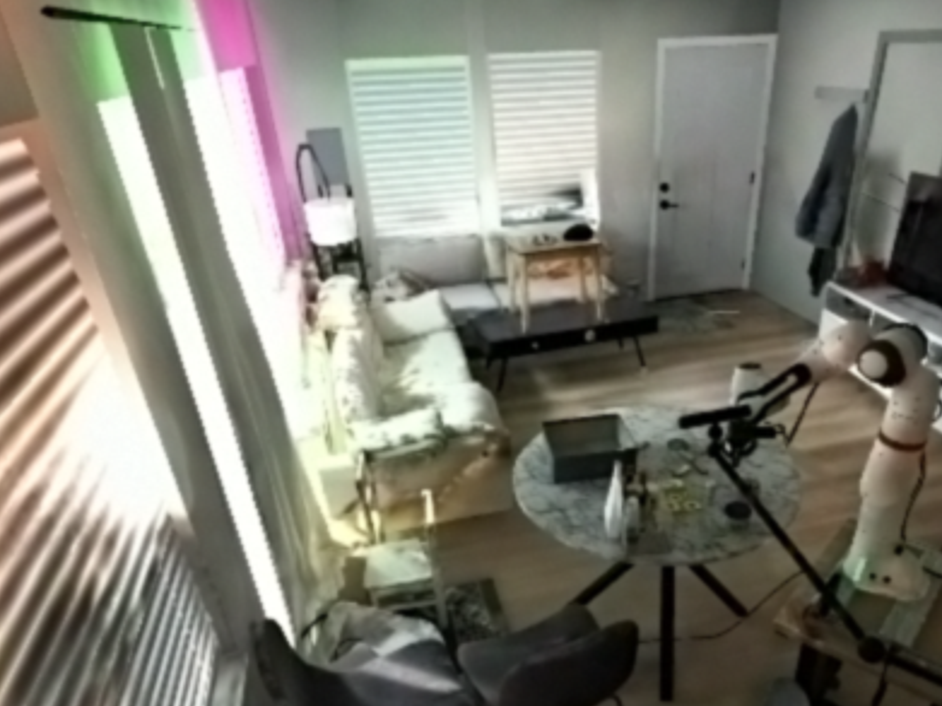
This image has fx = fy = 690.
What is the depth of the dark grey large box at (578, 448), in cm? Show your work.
Actual size ≈ 34.4 cm
Opposite edges: (545, 453), (635, 442)
Size in pixels = √((635 - 545)² + (453 - 442)²) = 91 px
Distance = focal length · actual size / size in pixels = 690 · 34.4 / 91 = 260.8 cm
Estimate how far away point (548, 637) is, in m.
2.264
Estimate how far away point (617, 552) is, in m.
2.148
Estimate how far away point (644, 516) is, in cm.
218.2
